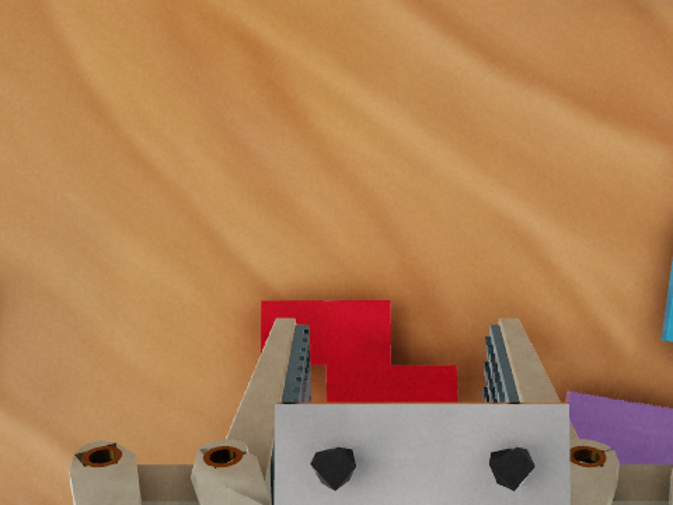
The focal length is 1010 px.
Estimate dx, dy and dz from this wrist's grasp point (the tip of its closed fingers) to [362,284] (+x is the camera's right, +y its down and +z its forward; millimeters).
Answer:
(-7, -16, 20)

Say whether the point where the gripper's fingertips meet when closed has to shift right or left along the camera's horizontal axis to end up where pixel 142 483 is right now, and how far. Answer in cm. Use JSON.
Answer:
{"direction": "left", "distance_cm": 4.3}

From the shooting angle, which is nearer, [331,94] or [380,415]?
[380,415]

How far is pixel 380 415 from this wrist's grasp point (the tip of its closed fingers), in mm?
125

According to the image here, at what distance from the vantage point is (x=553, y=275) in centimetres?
23.6

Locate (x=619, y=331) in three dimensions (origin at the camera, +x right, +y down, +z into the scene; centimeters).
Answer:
(6.6, 1.9, 23.4)

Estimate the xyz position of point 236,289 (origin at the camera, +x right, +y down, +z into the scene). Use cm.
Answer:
(-2.3, 0.9, 23.9)

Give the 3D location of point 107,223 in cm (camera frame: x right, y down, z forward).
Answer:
(-5.4, -0.7, 24.1)

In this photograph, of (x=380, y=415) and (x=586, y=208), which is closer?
(x=380, y=415)

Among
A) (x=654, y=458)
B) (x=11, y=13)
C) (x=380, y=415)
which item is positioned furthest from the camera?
(x=11, y=13)

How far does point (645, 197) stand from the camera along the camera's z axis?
237 mm

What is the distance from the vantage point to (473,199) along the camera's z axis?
0.783ft

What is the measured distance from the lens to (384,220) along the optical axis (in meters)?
0.239

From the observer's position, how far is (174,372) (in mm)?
237

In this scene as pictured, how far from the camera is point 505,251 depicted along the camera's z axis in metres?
0.237

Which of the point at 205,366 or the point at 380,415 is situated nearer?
the point at 380,415

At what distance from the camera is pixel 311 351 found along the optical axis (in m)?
0.231

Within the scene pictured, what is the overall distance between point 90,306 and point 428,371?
0.263ft

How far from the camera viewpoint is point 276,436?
93mm

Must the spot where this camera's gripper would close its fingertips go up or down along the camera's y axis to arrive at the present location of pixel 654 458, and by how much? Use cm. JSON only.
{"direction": "down", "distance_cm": 2.3}

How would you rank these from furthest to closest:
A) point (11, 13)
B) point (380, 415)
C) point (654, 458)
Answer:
point (11, 13)
point (654, 458)
point (380, 415)

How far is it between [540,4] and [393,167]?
0.053m

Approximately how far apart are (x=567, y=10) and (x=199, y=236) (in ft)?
0.339

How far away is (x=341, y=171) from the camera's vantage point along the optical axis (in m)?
0.240

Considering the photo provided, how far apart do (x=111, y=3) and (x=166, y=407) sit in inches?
3.84

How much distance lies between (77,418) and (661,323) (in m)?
0.138
